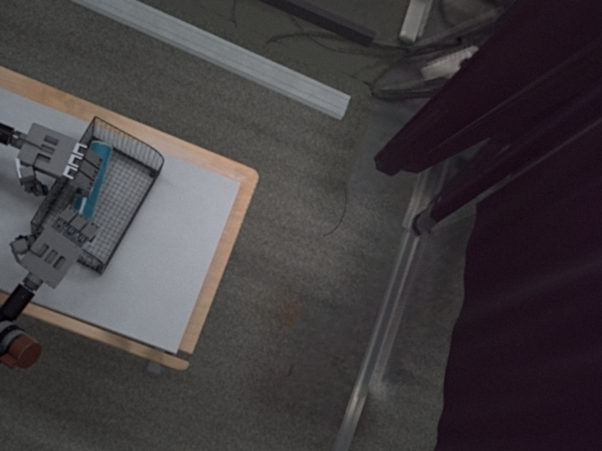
- Report the depth value at the black wire basket at 101,267. Give it in cm. Reply in plain English.
- The camera is separated from the black wire basket at 101,267 by 267 cm.
- the depth at pixel 20,191, in cm? Reply in plain English.
- Pixel 20,191 sits 268 cm from the camera.
- 500 cm — is pixel 157,203 closer than that to the camera? Yes or no?
- yes
